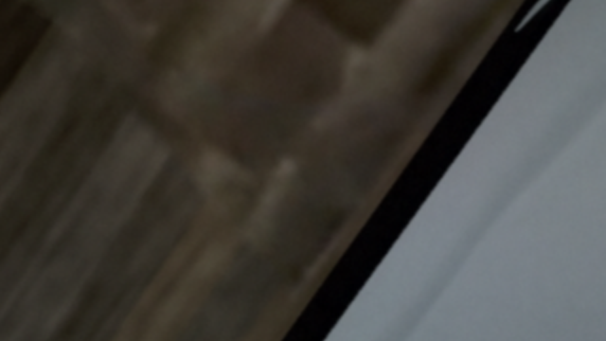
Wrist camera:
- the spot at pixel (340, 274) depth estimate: 1042mm
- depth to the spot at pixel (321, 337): 986mm
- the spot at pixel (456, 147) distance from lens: 975mm
